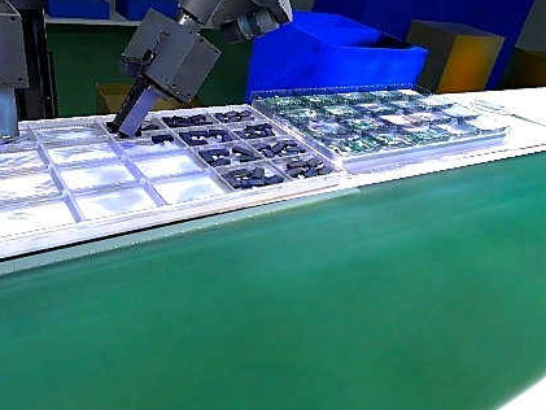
Input: Roughly how far is pixel (42, 251) from the clear divided tray seen at (116, 195) in the actual scene? Use centimetres. Round it.
Output: My estimate is 12 cm.
Input: So which is further, pixel (42, 251) or pixel (250, 230)?
Output: Probably pixel (250, 230).
Input: Is pixel (432, 203) set back farther from the camera than the clear divided tray seen at (116, 195)?
Output: yes
Input: pixel (405, 179) vs pixel (56, 216), which is further away
Output: Looks like pixel (405, 179).
